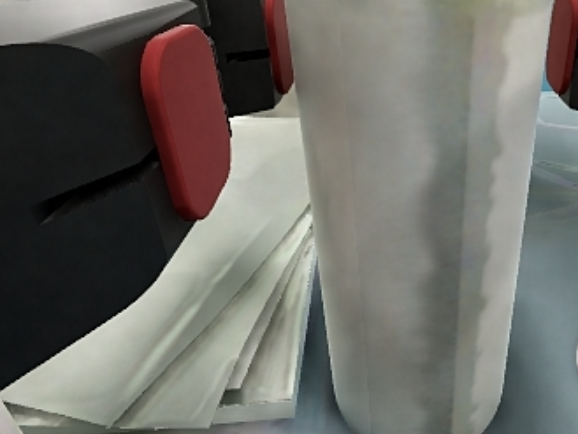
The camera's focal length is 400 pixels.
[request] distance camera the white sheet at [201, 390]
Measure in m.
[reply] 0.190 metres
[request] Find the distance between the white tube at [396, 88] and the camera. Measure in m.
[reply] 0.090 metres
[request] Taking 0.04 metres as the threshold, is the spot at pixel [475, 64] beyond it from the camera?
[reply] yes
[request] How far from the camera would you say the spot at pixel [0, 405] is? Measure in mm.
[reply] 183 millimetres
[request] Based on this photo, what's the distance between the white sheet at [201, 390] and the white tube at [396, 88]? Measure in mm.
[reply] 145 millimetres
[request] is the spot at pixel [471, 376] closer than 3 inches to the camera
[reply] no
